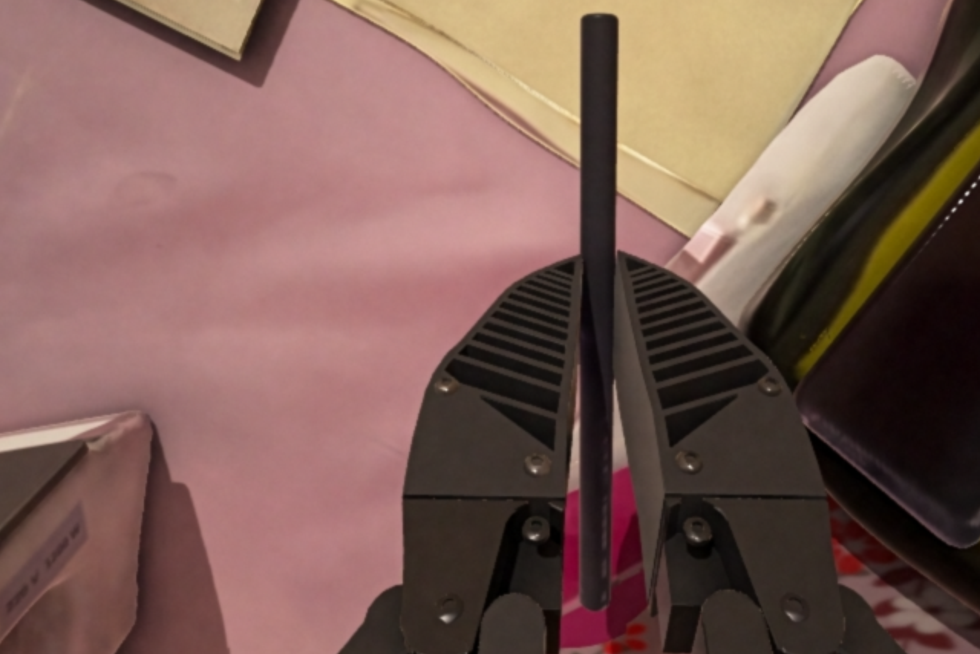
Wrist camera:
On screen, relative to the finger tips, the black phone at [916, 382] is lower.
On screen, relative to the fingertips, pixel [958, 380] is lower.
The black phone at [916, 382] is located 14.0 cm from the end effector's fingertips.
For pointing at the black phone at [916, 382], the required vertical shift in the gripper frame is down.
